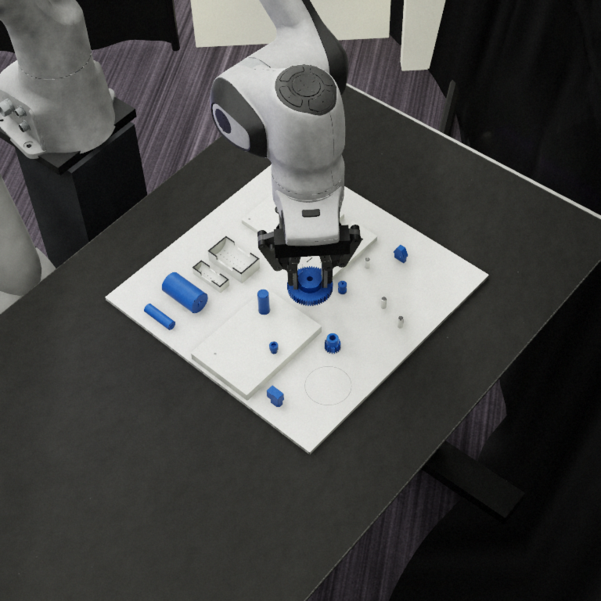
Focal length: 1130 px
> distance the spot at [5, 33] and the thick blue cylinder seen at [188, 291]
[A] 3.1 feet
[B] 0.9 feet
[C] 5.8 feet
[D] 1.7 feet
C
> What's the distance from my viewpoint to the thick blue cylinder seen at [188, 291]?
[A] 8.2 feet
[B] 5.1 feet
B
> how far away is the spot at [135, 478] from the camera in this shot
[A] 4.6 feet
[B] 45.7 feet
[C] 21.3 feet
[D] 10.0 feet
A
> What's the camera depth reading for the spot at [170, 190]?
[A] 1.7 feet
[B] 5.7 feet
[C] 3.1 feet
B
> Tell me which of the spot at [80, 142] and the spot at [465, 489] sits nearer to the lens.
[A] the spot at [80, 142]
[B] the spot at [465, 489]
A
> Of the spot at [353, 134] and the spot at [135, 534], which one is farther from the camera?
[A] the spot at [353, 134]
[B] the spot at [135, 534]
A
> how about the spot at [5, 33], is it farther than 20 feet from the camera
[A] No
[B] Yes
A
